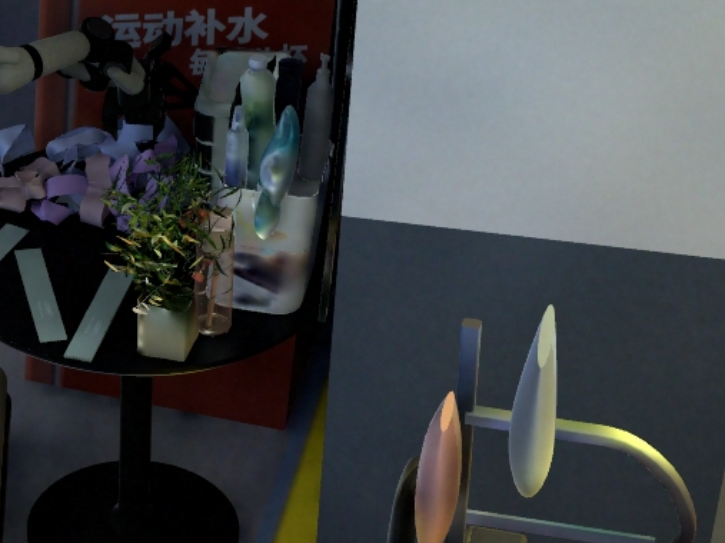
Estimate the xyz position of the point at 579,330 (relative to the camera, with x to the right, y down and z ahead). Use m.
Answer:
(0.367, 0.100, 4.248)

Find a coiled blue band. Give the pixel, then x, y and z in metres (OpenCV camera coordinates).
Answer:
(56, 147), at (-0.598, -0.242, 4.909)

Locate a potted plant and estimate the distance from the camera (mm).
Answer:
[175,319], 4477 mm

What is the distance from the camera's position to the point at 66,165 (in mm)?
5031

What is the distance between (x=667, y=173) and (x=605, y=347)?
363 mm

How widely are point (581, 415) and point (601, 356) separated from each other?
0.131m

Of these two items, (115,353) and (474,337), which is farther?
(115,353)

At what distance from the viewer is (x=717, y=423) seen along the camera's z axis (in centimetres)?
432.9

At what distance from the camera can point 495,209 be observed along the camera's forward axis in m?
4.129

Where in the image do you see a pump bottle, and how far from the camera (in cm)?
[308,169], 464.5 cm

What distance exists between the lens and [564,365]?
4292 mm

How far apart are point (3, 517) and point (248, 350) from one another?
811 millimetres

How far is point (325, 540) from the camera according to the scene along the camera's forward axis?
4569 millimetres

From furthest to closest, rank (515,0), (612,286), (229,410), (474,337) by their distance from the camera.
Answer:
(229,410) > (612,286) > (515,0) > (474,337)

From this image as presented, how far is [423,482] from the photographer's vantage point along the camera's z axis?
3.138 metres

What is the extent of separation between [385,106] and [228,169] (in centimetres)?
57.1

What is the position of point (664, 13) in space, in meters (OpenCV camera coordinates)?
(0.467, -0.399, 3.894)

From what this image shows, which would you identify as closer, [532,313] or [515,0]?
[515,0]

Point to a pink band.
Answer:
[95, 206]

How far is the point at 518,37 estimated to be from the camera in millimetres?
3944

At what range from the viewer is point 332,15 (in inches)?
194.02
